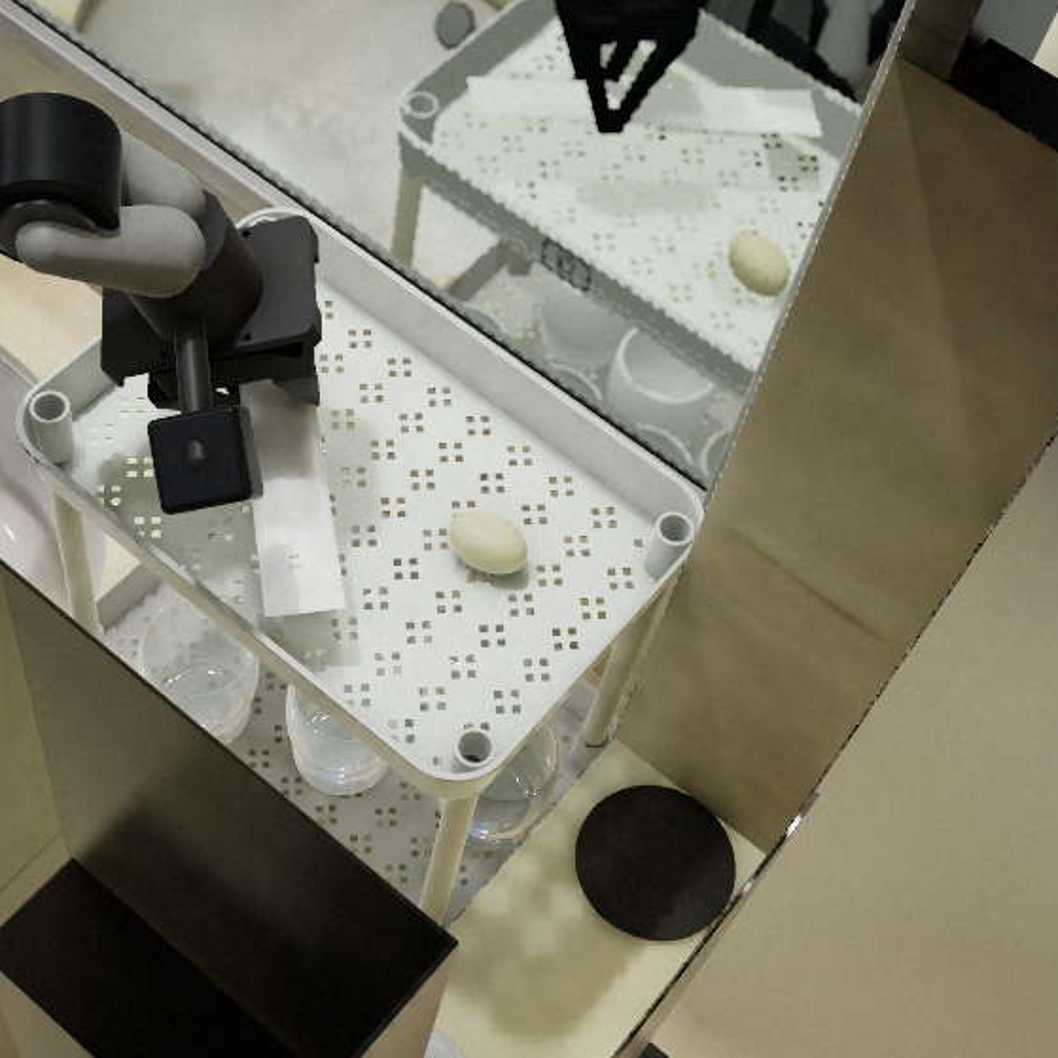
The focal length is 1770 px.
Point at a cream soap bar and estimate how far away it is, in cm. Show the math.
Location: (481, 532)
Edges: (448, 529), (527, 555)
Size in the image = √((527 - 448)² + (555 - 529)²) = 83 px
True size ≈ 4.1 cm
Depth = focal length × true size / size in the image = 1770 × 4.1 / 83 = 87.4 cm
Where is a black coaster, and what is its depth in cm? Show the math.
Location: (686, 864)
Edges: (575, 863), (736, 863)
Size in the image = 736 - 575 = 161 px
True size ≈ 9.1 cm
Depth = focal length × true size / size in the image = 1770 × 9.1 / 161 = 100.0 cm
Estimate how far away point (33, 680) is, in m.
0.331
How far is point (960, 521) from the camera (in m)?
0.709
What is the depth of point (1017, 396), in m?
0.644
